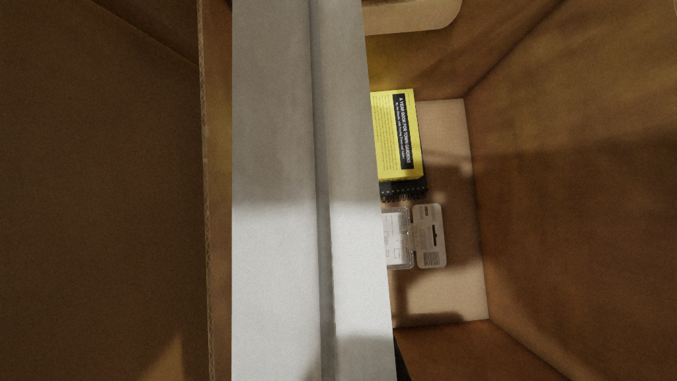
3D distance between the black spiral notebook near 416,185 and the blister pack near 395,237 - 9.3 centimetres
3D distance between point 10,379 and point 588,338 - 42.4 centimetres
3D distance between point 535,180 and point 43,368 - 43.3 centimetres
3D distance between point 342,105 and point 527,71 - 33.3 centimetres
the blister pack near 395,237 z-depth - 36.7 centimetres
